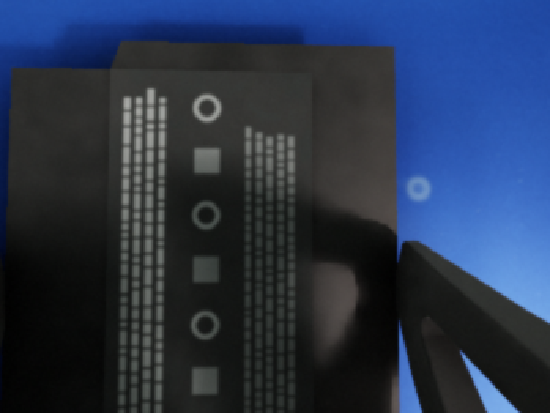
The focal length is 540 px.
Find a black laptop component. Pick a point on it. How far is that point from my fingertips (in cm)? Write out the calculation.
Where the fingertips would meet: pixel (204, 268), depth ≈ 11.0 cm
Black laptop component: pixel (191, 393), depth ≈ 10.9 cm
Forward = object depth - fingertip depth = 10.9 - 11.0 = -0.1 cm
Right of the fingertips ≈ -0.3 cm
Down from the fingertips ≈ 2.5 cm
Straight-line distance = sqrt(forward^2 + right^2 + down^2) = sqrt((-0.1)^2 + (-0.3)^2 + 2.5^2) = 2.5 cm
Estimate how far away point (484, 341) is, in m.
0.079
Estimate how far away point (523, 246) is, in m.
0.140
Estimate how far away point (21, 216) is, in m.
0.110
